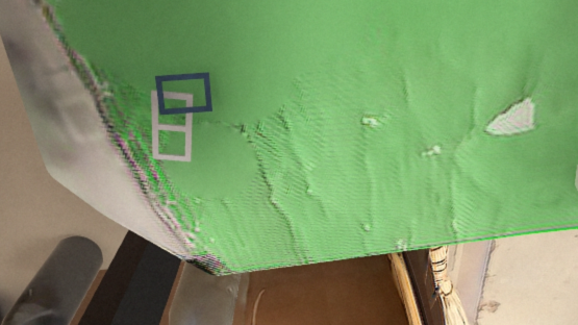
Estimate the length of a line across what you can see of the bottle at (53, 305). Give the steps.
True size ~ 8.5 cm
Edge pixels: (25, 289), (73, 317)
Size in the image = sqrt((73 - 25)**2 + (317 - 289)**2) = 56 px
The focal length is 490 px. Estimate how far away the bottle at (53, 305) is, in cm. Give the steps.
Distance from the camera = focal length * true size / size in the image = 490 * 8.5 / 56 = 74.4 cm
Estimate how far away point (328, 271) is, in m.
0.758
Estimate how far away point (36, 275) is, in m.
0.774
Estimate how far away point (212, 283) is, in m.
0.636
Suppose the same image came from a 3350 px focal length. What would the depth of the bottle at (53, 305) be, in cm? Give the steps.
Distance from the camera = focal length * true size / size in the image = 3350 * 8.5 / 56 = 508.5 cm
